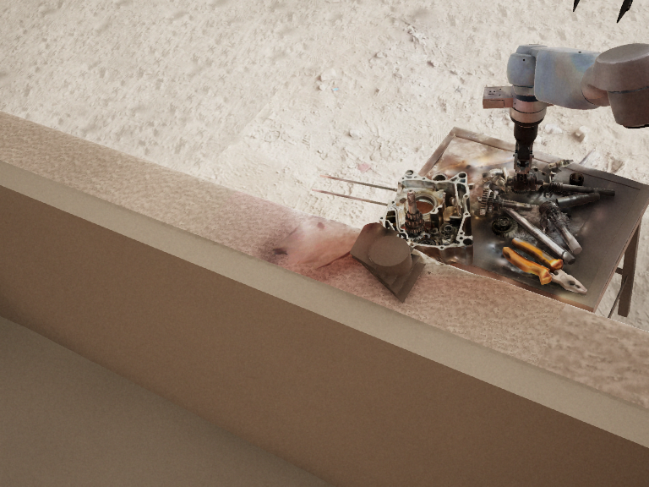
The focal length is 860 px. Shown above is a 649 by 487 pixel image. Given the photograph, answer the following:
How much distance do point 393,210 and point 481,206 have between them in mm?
193

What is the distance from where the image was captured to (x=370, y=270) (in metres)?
1.529

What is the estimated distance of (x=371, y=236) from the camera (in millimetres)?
1547

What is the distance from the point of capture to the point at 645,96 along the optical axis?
1.299 meters

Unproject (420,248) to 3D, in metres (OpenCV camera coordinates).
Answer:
(0.203, 0.012, 1.832)

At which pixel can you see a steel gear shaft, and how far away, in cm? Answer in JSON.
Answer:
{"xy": [494, 203], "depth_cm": 190.6}

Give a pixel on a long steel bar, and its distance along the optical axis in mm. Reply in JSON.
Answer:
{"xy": [537, 233], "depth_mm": 1859}

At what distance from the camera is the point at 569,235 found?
1822 millimetres

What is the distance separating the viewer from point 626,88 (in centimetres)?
130.4

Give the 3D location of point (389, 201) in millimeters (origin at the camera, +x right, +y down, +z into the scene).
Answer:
(144, -93, 1930)

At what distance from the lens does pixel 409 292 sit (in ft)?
4.903

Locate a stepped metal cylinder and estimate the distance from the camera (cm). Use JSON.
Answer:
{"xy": [562, 204], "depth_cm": 190.2}

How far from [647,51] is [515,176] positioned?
608 mm

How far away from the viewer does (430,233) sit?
6.263 feet

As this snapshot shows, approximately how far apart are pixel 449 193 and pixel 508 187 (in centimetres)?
13.3

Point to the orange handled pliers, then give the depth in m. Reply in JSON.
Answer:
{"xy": [526, 267], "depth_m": 1.798}

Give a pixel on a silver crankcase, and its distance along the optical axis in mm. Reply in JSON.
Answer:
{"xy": [447, 241], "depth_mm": 1887}

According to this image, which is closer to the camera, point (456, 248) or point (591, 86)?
point (591, 86)

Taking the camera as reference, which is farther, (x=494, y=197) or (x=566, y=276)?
(x=494, y=197)

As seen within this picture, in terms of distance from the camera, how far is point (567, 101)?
4.869 ft

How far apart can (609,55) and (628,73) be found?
58 millimetres
